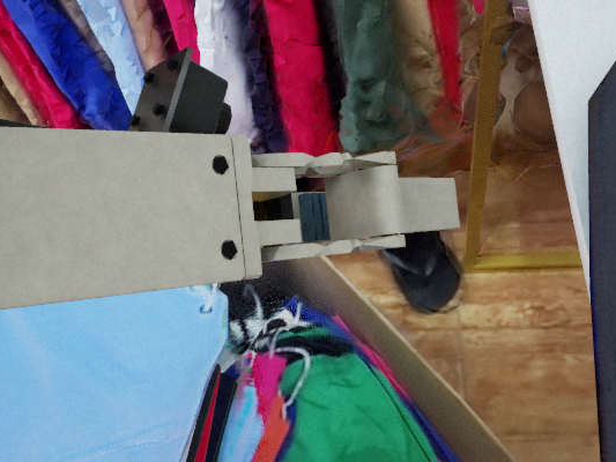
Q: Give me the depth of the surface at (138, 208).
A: 17.4cm
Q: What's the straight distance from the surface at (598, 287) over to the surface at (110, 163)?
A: 20.8cm
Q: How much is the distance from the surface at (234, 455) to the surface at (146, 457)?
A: 25.9cm
